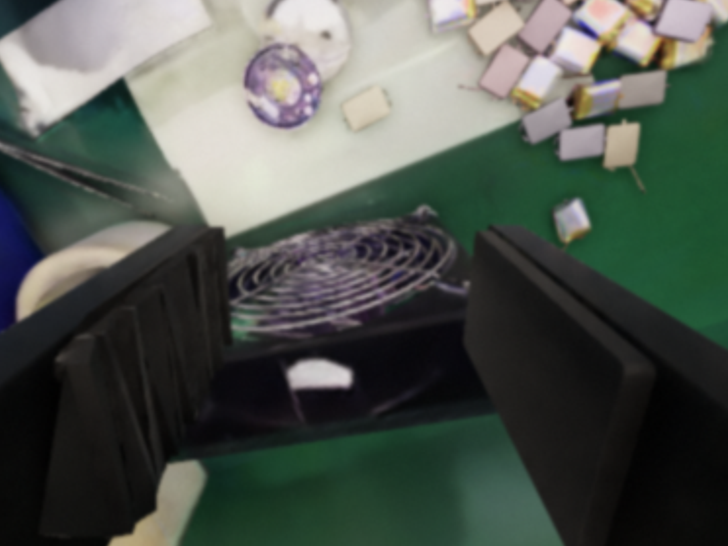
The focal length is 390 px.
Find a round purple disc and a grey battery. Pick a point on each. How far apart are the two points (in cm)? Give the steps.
Round purple disc: pixel (284, 79), depth ≈ 20.6 cm
Grey battery: pixel (633, 92), depth ≈ 20.9 cm
Difference across the image ≈ 18.7 cm
Depth difference = 20.9 − 20.6 = 0.3 cm
Distance = √(difference across the image² + depth difference²) = √(18.7² + 0.3²) = 18.7 cm
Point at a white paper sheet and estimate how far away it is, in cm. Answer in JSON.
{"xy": [92, 22], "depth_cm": 20.8}
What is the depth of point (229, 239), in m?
0.249
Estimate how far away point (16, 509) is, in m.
0.034
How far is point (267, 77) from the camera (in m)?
0.208
